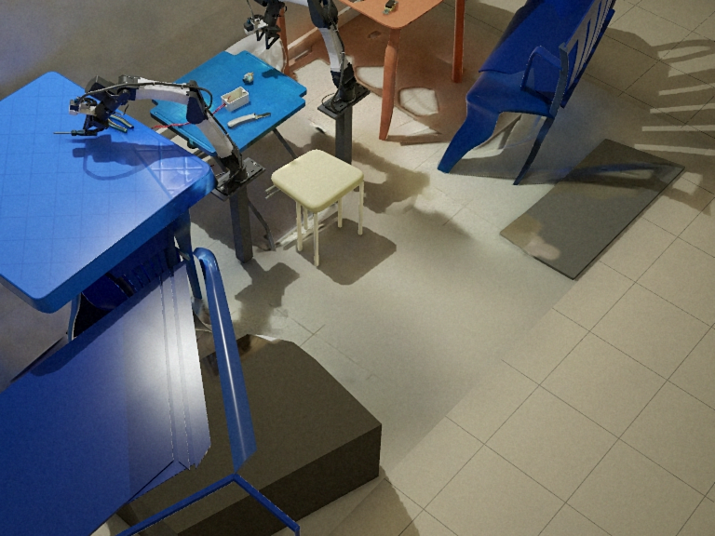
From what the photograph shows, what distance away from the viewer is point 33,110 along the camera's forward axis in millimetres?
3738

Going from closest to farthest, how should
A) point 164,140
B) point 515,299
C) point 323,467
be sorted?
1. point 323,467
2. point 164,140
3. point 515,299

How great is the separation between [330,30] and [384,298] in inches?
42.60

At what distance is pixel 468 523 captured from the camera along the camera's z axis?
3.460 m

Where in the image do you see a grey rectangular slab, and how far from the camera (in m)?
[545, 232], 4.365 m

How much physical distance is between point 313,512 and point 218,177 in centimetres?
172.0

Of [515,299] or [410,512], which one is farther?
[515,299]

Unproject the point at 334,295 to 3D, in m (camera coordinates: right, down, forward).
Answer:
(-0.092, 0.111, 4.120)

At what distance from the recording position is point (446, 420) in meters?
3.735

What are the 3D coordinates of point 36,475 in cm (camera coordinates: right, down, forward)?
(-93.8, 60.9, 297.5)

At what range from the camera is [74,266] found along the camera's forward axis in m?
3.253

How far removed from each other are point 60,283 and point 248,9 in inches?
79.04

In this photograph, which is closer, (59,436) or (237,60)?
(59,436)

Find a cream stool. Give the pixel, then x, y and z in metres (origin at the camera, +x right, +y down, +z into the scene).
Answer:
[327,177], at (-0.121, -0.362, 4.061)

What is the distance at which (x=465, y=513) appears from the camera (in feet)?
11.435

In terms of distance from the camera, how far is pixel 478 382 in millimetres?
3850

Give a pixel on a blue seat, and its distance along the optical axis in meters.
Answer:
[530, 81], 4.414 meters

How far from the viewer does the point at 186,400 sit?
316.6 cm

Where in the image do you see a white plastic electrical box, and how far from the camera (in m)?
(242, 100), 4.135 m

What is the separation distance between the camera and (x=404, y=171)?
15.161 ft

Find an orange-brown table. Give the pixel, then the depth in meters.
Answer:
[420,8], 4.290 meters

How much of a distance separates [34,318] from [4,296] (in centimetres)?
18.4
